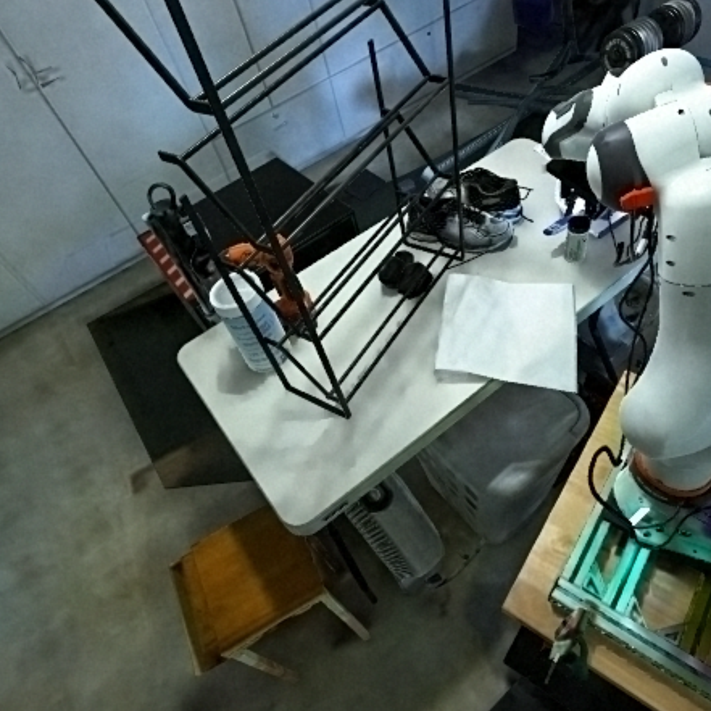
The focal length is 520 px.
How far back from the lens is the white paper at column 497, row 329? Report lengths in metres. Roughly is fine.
1.1
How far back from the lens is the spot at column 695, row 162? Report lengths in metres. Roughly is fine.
0.6
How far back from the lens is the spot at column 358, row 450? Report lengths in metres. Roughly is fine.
1.0
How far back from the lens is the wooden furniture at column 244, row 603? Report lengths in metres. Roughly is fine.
1.2
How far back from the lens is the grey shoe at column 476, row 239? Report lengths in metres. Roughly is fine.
1.3
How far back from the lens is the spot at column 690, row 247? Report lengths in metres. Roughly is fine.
0.5
